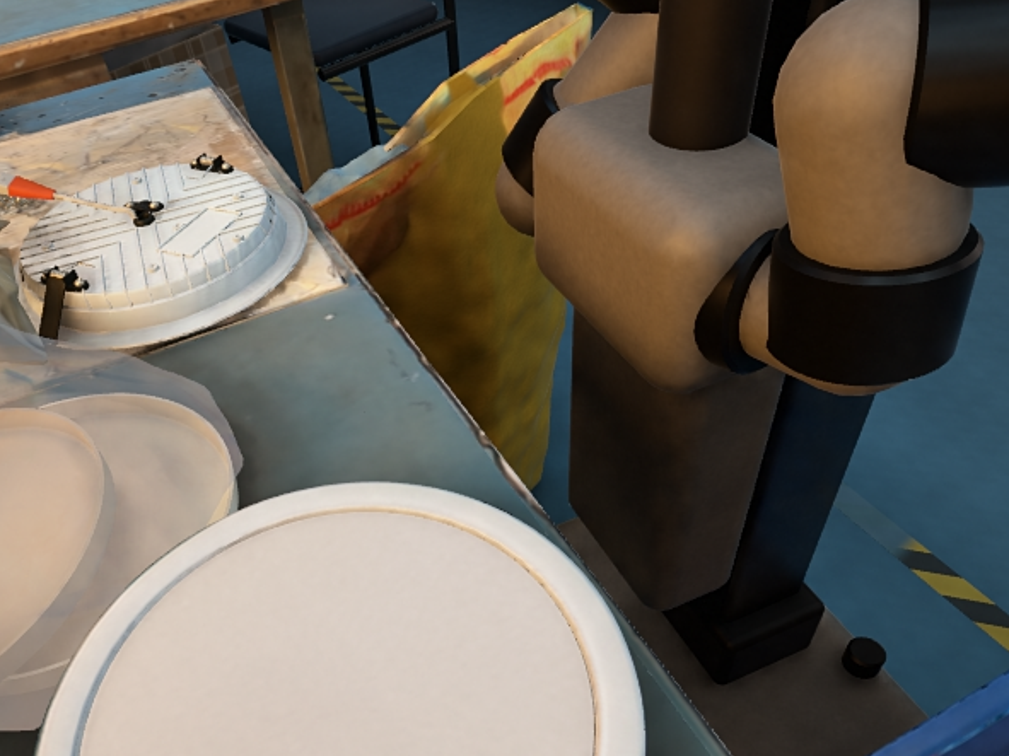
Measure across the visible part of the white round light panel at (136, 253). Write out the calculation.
True span ≈ 15.9 cm
Edge pixels: (17, 263), (307, 239)
Span in pixels = sqrt((307 - 17)^2 + (263 - 239)^2) = 291 px
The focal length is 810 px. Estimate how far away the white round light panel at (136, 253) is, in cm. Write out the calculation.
Distance from the camera = focal length * true span / span in pixels = 810 * 15.9 / 291 = 44.3 cm
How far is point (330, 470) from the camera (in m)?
0.347
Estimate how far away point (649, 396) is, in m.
0.589
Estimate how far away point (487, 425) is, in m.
1.125
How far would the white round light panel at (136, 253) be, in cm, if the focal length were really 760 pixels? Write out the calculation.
Distance from the camera = focal length * true span / span in pixels = 760 * 15.9 / 291 = 41.5 cm
